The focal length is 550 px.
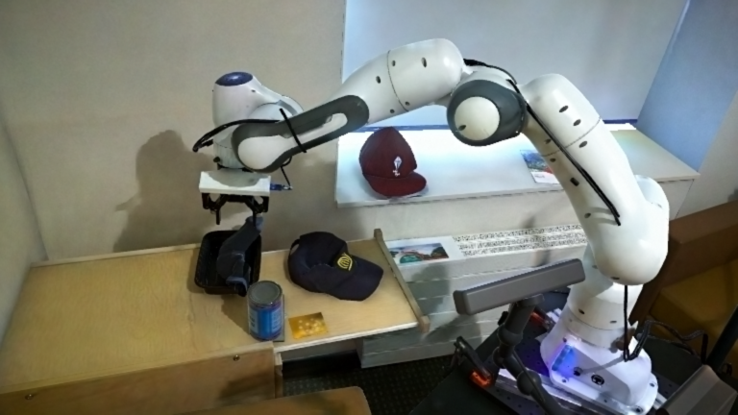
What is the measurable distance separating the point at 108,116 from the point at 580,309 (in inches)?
44.36

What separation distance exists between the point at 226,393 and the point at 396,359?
787 mm

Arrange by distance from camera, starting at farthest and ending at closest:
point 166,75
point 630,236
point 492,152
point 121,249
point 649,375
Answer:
point 492,152 > point 121,249 > point 166,75 > point 649,375 > point 630,236

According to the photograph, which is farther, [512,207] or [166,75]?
[512,207]

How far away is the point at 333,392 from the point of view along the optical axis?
115.1 cm

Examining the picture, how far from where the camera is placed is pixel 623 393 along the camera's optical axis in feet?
3.31

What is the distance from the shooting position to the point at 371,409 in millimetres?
1933

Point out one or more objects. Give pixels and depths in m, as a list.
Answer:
- black sock [233, 278]: 1.245 m
- maroon cap [388, 161]: 1.647 m
- navy blue cap [329, 270]: 1.387 m
- blue can [266, 329]: 1.184 m

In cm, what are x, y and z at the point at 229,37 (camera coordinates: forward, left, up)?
(126.9, 32.4, 39.3)

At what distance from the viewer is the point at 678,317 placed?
1.79m

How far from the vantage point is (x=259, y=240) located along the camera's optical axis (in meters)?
1.43

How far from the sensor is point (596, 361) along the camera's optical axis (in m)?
1.01

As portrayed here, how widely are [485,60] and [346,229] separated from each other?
757mm

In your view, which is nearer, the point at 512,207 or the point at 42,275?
the point at 42,275

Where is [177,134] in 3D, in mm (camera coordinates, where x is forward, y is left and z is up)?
(1369, 479, 184)

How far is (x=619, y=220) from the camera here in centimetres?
84.7

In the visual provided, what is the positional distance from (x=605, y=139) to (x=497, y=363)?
39.5 centimetres

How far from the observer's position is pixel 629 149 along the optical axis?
2040 mm
